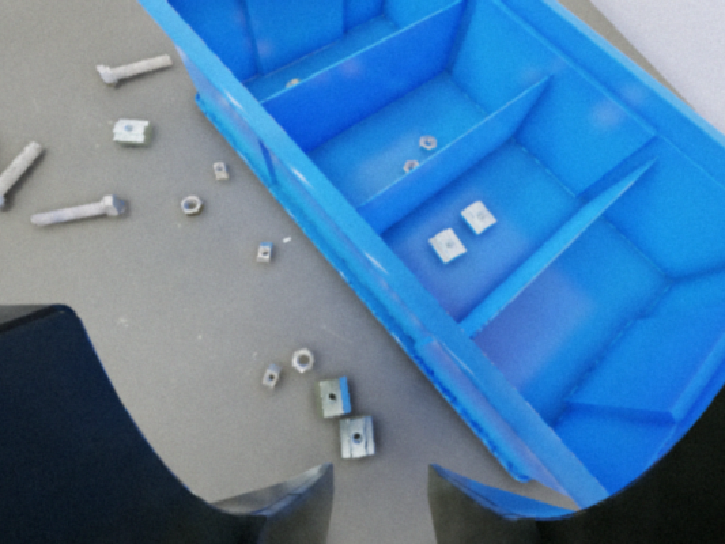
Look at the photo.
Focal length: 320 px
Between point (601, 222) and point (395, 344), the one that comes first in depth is point (395, 344).
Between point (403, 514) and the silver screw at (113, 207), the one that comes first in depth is point (403, 514).
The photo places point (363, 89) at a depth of 0.223 meters.
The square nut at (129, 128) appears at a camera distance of 0.232 meters.
